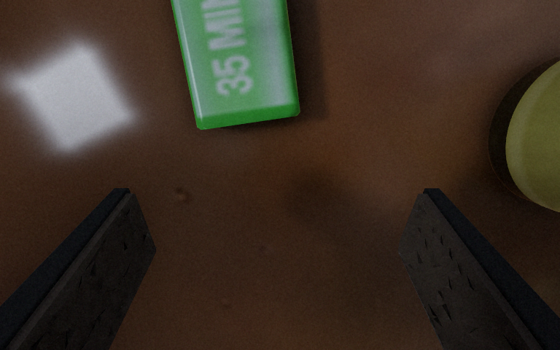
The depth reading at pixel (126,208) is 7 centimetres.
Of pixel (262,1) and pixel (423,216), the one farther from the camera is pixel (262,1).
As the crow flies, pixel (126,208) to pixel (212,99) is 6 centimetres.
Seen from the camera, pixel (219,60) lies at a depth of 11 centimetres.
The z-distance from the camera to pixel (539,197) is 12 centimetres.
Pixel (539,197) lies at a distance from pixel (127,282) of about 17 centimetres.
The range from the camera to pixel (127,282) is 7 centimetres.
